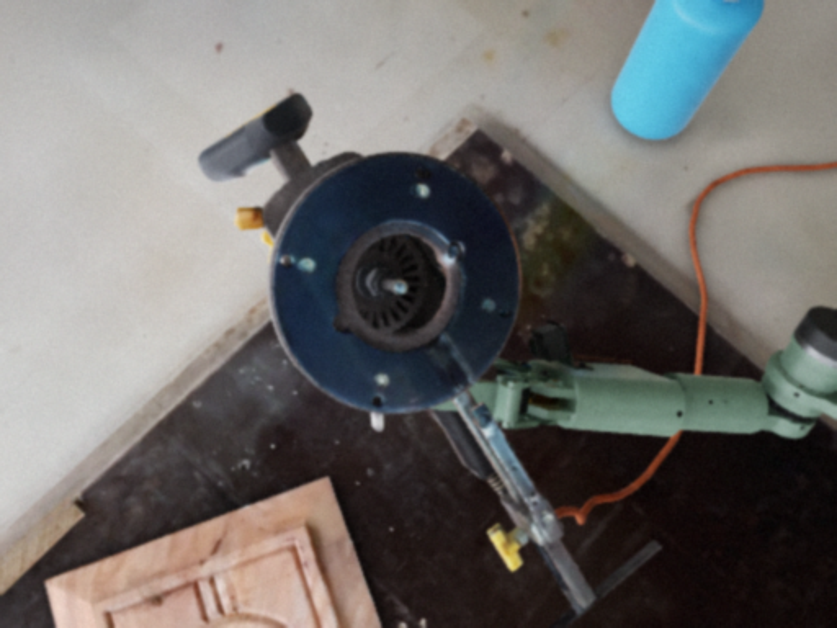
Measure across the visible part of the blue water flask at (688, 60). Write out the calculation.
Physical size ≈ 11.0 cm
Edge pixels: (642, 29), (717, 80)
Size in the image = √((717 - 642)² + (80 - 29)²) = 91 px
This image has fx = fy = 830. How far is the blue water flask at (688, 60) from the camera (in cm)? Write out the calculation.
Depth = focal length × physical size / size in the image = 830 × 11.0 / 91 = 100.3 cm
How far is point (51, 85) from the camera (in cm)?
109.9
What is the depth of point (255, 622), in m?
0.856
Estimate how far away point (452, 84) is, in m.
1.139
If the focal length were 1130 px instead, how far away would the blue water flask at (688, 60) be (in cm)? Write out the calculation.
Depth = focal length × physical size / size in the image = 1130 × 11.0 / 91 = 136.6 cm
